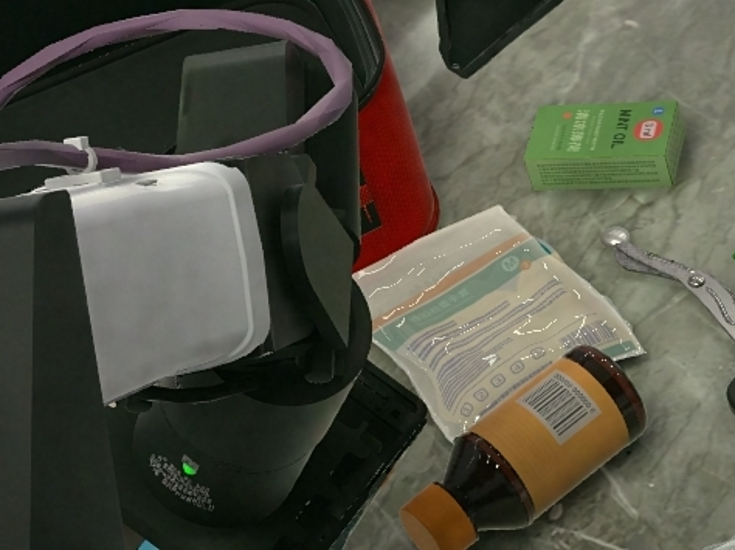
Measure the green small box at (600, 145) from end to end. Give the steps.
Actual size: about 6.8 cm
Opposite edges: (527, 148), (683, 143)
Size in pixels = sqrt((683 - 527)^2 + (148 - 143)^2) = 156 px
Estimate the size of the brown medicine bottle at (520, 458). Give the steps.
Actual size: about 8.2 cm
Opposite edges: (460, 506), (626, 376)
Size in pixels = sqrt((626 - 460)^2 + (506 - 376)^2) = 211 px
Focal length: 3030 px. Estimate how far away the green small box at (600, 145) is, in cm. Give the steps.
Distance = focal length * actual size / size in pixels = 3030 * 6.8 / 156 = 132.1 cm
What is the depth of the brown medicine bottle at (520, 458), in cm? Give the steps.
Distance = focal length * actual size / size in pixels = 3030 * 8.2 / 211 = 117.8 cm
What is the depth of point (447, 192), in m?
1.33
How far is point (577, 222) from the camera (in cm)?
130.1
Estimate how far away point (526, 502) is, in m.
1.15
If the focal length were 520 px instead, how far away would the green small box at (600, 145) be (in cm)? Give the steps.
Distance = focal length * actual size / size in pixels = 520 * 6.8 / 156 = 22.7 cm
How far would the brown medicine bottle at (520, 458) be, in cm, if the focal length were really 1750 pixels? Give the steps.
Distance = focal length * actual size / size in pixels = 1750 * 8.2 / 211 = 68.0 cm
